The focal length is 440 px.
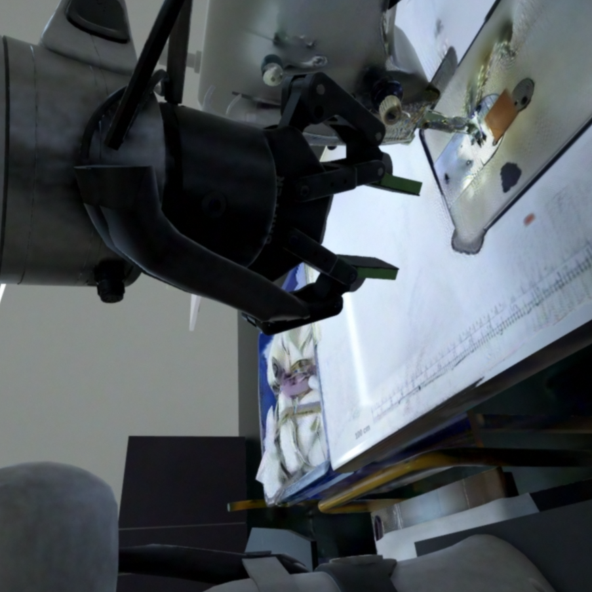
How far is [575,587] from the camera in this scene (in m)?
0.279

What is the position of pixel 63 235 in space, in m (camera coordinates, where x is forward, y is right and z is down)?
(0.144, -0.077, -0.020)

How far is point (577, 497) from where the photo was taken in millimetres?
967

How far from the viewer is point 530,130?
35.4 centimetres

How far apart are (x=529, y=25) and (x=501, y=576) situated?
42.5 centimetres

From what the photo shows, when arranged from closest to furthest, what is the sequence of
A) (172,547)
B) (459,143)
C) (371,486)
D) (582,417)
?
(172,547) < (459,143) < (371,486) < (582,417)

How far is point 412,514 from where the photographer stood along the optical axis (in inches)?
33.59

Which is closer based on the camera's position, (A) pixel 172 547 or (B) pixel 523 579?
(B) pixel 523 579

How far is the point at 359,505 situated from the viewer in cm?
100.8

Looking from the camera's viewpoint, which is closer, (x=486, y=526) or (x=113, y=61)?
(x=113, y=61)

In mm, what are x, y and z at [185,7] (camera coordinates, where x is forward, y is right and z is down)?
(178, -45, -117)

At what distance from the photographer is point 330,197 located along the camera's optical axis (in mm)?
245

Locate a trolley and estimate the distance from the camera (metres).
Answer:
[343,502], 0.866 metres

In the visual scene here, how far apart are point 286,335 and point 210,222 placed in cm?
88.5

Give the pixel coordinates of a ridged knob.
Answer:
(387,107)

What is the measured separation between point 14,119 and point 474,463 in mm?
659

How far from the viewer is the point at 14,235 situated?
0.449 ft

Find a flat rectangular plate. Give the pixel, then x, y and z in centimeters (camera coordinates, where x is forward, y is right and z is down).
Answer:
[455, 158], at (44.5, 16.1, -13.8)

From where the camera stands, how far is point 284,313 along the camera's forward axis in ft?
0.549

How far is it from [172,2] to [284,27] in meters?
0.193
